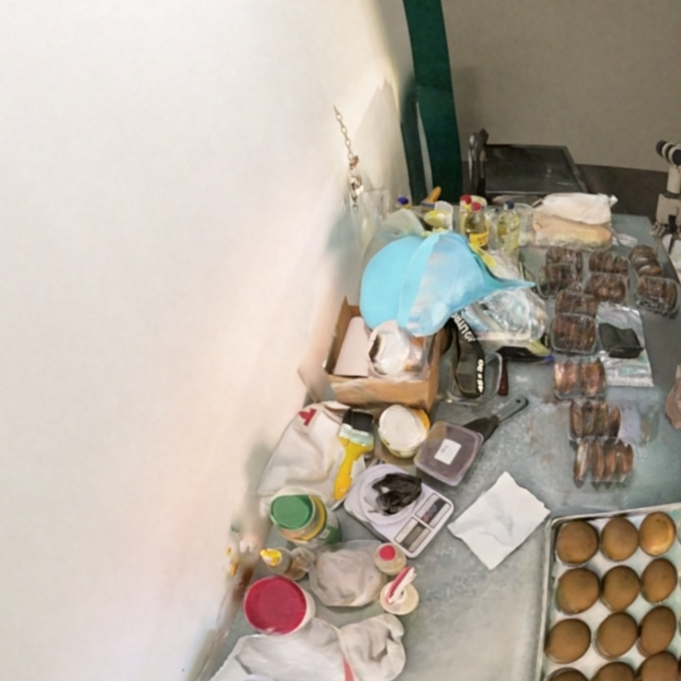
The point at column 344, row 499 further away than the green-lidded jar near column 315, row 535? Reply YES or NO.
YES
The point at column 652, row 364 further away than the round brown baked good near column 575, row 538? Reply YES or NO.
YES
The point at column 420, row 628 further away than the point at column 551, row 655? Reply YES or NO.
YES
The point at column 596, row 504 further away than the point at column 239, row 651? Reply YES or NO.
YES
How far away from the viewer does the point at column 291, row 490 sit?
73.5 centimeters
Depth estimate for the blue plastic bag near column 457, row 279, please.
83.3 centimeters
